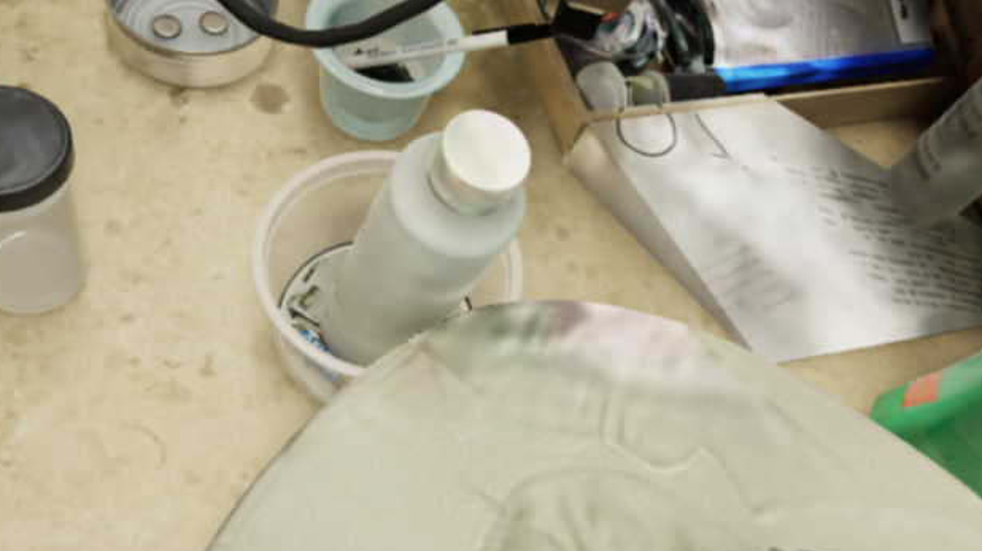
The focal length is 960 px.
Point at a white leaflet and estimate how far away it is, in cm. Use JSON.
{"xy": [687, 188], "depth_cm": 54.9}
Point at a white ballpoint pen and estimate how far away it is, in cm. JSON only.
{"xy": [501, 35], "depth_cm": 49.0}
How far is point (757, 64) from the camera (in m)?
0.615
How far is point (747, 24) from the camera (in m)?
0.624
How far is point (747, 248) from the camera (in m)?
0.553
